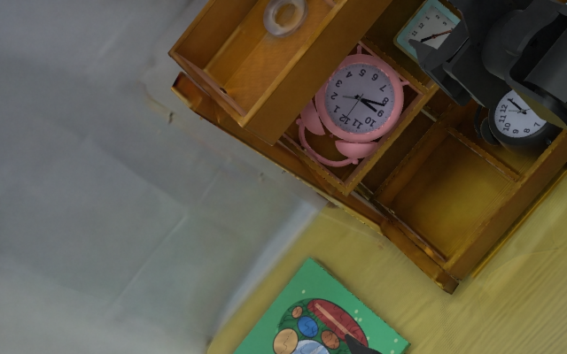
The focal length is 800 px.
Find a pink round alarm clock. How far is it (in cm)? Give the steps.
Pixel: (370, 92)
Edges: (315, 158), (390, 66)
Span in the image = √((390 - 315)² + (158 - 66)²) = 119 px
Actual span ≈ 12.4 cm
Depth = focal length × actual span / span in the image = 800 × 12.4 / 119 = 83.4 cm
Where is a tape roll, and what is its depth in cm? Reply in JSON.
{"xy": [289, 28], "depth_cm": 74.3}
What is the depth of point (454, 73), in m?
0.655
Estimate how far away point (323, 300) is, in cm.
103.6
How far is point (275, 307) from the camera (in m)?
1.071
